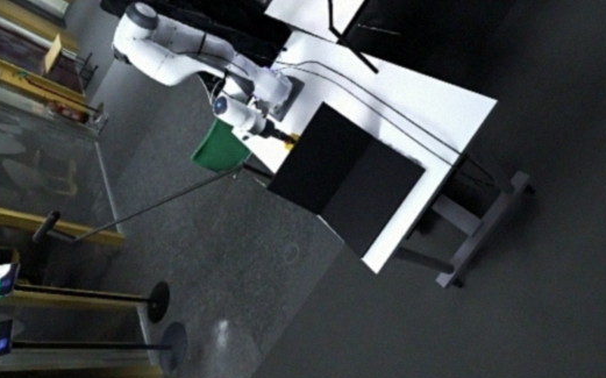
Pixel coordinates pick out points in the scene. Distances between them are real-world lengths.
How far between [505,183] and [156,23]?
1402 mm

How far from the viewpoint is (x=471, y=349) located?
5.183 feet

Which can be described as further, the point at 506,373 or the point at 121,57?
the point at 506,373

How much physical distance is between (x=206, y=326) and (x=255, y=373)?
24.77 inches

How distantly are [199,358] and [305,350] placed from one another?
1008mm

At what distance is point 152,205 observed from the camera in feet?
4.292

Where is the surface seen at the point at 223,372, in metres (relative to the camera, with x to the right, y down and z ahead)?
(-0.523, 1.201, 2.540)

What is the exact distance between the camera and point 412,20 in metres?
2.317

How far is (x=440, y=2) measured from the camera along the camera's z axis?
220.6 centimetres

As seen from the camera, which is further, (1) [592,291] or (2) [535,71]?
(2) [535,71]

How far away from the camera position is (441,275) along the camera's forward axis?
163.5 centimetres

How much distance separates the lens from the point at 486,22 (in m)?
1.953

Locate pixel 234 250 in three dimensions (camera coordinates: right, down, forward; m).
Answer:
(-0.520, 0.455, 2.849)

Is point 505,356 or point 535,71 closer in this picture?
point 505,356

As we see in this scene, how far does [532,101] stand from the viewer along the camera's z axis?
1.682 m

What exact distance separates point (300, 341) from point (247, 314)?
513 millimetres

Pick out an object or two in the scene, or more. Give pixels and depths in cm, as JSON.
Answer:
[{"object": "laptop", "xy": [330, 187], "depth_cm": 129.5}]

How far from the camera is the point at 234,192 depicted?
3077mm
